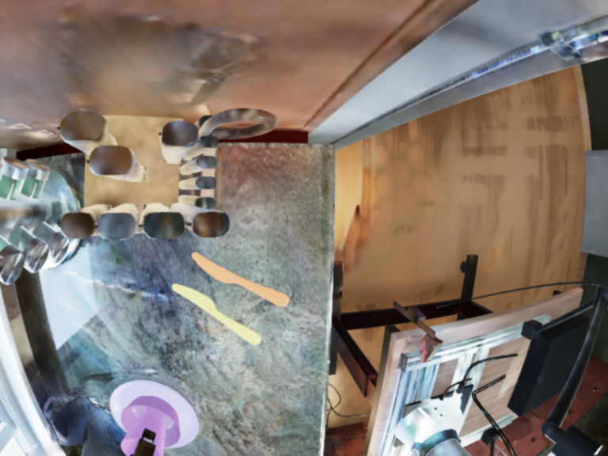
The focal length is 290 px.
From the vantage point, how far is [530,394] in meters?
0.723

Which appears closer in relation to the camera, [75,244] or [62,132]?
[62,132]

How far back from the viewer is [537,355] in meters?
0.738

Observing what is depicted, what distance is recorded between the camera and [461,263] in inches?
63.17

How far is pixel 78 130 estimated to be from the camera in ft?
0.334

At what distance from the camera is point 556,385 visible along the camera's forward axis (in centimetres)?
76.8

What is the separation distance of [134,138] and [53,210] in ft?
0.898

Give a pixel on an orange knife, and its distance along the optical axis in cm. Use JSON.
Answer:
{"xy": [224, 273], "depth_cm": 44.6}

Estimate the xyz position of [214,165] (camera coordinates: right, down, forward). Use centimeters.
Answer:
(-7.0, -4.9, 21.9)

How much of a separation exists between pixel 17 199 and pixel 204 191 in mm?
283

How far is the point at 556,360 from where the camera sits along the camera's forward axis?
728 mm

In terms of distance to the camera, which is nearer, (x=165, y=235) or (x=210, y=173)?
(x=165, y=235)

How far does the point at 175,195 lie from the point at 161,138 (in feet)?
0.381

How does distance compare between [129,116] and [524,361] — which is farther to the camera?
[524,361]

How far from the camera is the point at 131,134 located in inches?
8.51

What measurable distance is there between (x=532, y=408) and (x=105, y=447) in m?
1.386

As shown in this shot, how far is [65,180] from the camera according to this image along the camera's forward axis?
0.361 m

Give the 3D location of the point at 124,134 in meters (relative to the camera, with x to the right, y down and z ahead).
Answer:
(-0.156, -0.081, 0.213)
